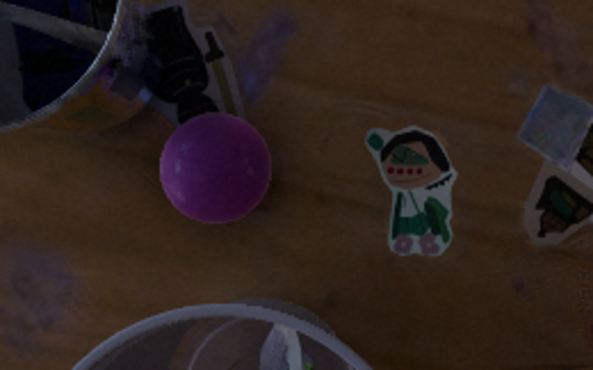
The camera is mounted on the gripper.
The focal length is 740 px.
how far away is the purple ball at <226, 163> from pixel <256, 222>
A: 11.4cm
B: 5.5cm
B
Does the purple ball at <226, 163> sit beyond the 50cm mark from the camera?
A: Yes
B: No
B
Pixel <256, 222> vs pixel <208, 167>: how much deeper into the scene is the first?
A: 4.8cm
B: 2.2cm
A
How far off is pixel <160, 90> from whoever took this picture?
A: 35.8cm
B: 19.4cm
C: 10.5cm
A
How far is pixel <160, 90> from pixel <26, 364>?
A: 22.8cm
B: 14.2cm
B
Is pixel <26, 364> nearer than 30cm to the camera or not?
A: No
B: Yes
A
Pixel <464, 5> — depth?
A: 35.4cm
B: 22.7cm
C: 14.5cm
A
